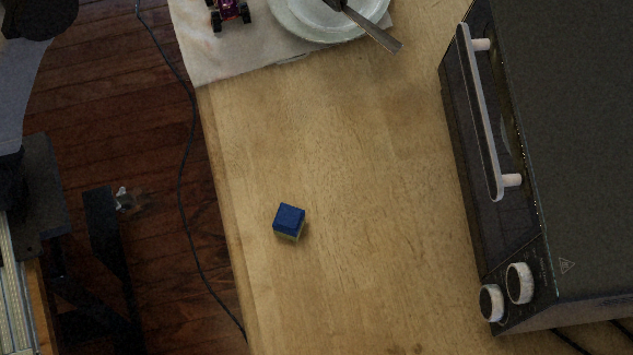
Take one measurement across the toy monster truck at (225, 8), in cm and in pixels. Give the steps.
Physical size ≈ 5.0 cm
Edges: (211, 13), (246, 3)
Size in pixels = √((246 - 211)² + (13 - 3)²) = 36 px
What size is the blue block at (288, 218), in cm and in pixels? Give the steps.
Physical size ≈ 3.6 cm
Edges: (283, 233), (293, 206)
Size in pixels = √((293 - 283)² + (233 - 206)²) = 29 px
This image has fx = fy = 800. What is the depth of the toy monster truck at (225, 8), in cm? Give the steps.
Distance = focal length · physical size / size in pixels = 800 · 5.0 / 36 = 111.1 cm
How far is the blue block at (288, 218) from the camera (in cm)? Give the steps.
Distance = focal length · physical size / size in pixels = 800 · 3.6 / 29 = 99.3 cm
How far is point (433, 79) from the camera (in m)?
1.07
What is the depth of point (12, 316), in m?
1.03
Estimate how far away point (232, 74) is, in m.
1.08
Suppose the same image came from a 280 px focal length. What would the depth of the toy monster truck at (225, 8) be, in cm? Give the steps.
Distance = focal length · physical size / size in pixels = 280 · 5.0 / 36 = 38.9 cm
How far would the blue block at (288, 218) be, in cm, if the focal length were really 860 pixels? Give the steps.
Distance = focal length · physical size / size in pixels = 860 · 3.6 / 29 = 106.8 cm
